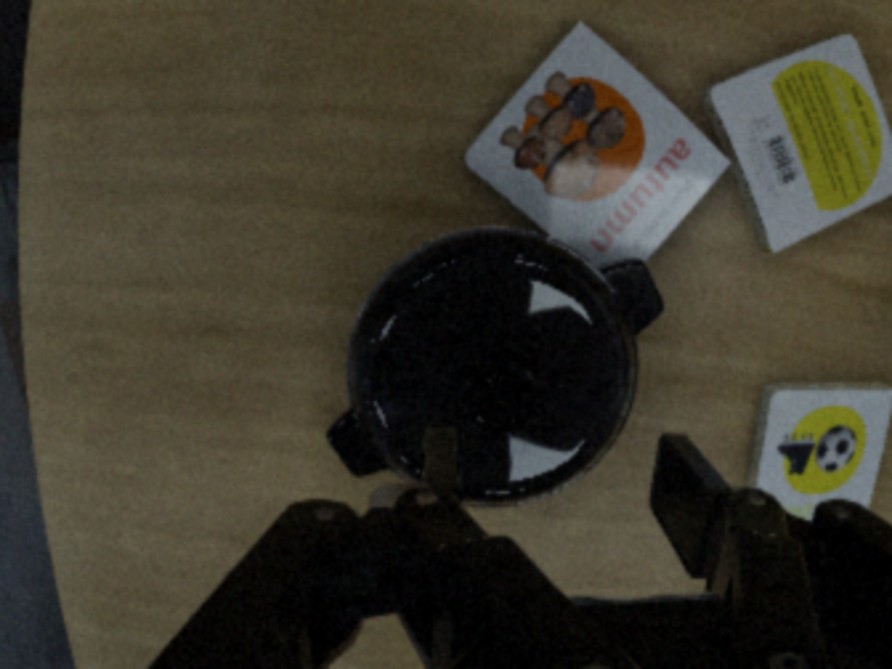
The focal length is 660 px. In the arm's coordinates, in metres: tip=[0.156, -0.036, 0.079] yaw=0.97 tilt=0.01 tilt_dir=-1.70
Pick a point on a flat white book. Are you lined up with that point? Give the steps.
Flat white book: at (787, 173)
Spot straight below the gripper: (516, 355)
Offset right in the picture ≈ 0.143 m
Offset up in the picture ≈ 0.086 m
Picture right, in the arm's axes = (cos(yaw), sin(yaw)) = (cos(0.97), sin(0.97)) = (0.565, 0.825)
Picture up, in the arm's axes = (-sin(yaw), cos(yaw)) = (-0.825, 0.565)
Move = offset right · picture right + offset up · picture up = 0.143 · (0.565, 0.825) + 0.086 · (-0.825, 0.565) = (0.010, 0.167) m
Goal = tip + move = (0.156, -0.036) + (0.010, 0.167) = (0.166, 0.131) m
Distance to move = √(0.010² + 0.167²) = 0.167 m
Lined up (within 0.02 m)? 0.167 ≥ 0.02, so no
